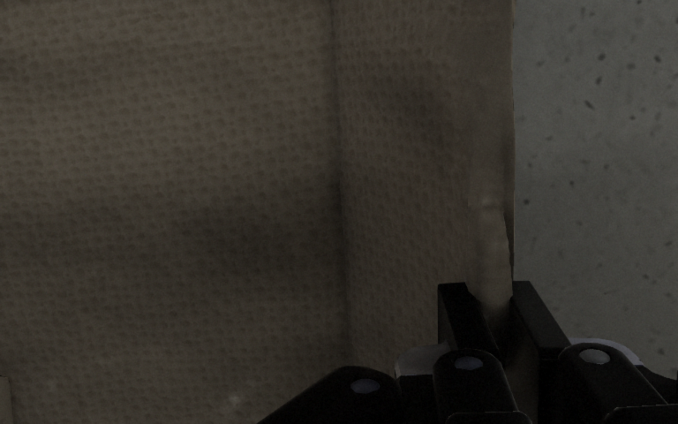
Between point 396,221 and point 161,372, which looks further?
point 161,372

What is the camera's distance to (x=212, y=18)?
0.235 meters

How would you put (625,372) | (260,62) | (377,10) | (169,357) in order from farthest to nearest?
(169,357)
(260,62)
(377,10)
(625,372)

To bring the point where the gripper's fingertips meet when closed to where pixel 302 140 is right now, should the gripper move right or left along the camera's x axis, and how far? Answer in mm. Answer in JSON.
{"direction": "left", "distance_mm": 46}

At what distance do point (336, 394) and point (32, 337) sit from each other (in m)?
0.197

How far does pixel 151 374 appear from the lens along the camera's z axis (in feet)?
0.900

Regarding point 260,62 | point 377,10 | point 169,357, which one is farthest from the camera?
point 169,357

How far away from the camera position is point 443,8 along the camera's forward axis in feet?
0.581

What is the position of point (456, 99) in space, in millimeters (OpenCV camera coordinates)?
(28, -27, 173)

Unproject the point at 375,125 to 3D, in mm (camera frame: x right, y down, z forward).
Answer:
(11, -26, 216)

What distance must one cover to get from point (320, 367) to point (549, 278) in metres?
0.089

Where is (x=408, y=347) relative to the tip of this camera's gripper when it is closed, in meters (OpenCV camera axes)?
(-0.013, 0.016, 0.052)

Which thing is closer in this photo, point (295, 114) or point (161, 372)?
point (295, 114)

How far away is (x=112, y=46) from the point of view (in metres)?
0.242

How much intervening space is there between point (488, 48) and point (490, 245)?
0.045 metres

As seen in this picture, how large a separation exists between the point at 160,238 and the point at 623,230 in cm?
16.4

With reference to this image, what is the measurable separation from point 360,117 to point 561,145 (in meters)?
0.074

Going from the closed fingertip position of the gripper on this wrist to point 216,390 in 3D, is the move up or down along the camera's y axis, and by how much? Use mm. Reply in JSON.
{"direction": "down", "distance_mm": 42}

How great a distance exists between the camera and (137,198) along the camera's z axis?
0.839ft

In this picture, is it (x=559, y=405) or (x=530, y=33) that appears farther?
(x=530, y=33)

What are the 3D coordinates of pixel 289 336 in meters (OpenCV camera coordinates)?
(-0.018, 0.045, 0.262)

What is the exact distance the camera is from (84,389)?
10.96 inches

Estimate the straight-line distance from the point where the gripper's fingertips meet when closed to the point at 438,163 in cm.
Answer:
4.2

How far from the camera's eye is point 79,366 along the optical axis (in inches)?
10.86

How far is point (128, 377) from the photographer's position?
27.6cm

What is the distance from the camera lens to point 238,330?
26.4 centimetres

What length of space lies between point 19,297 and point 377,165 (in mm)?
147
